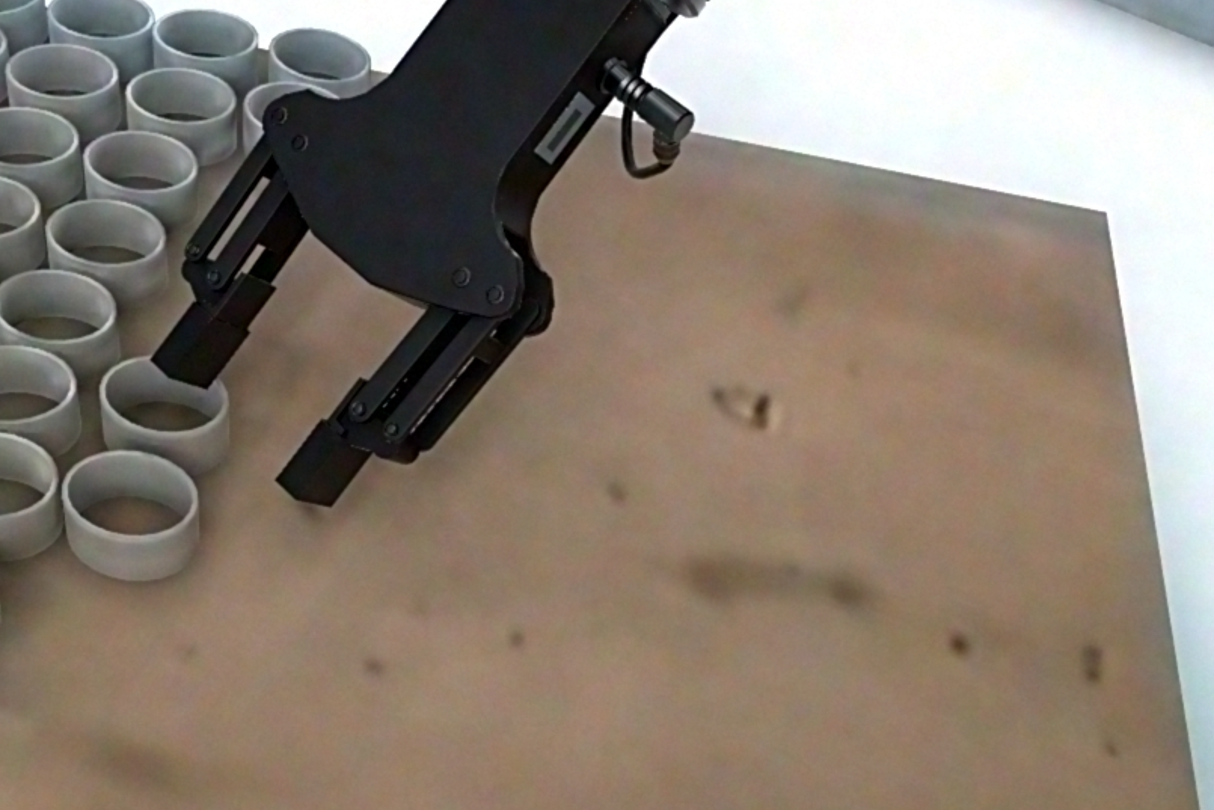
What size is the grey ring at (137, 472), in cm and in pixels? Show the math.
Real size ≈ 3.3 cm
Opposite edges: (64, 515), (199, 515)
Size in pixels = 199 - 64 = 135 px
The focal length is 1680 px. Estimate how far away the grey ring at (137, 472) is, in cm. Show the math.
Depth = focal length * real size / size in pixels = 1680 * 3.3 / 135 = 41.1 cm
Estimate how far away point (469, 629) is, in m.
0.43
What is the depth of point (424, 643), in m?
0.43
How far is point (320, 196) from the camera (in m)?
0.42
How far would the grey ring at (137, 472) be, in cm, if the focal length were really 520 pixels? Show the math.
Depth = focal length * real size / size in pixels = 520 * 3.3 / 135 = 12.7 cm
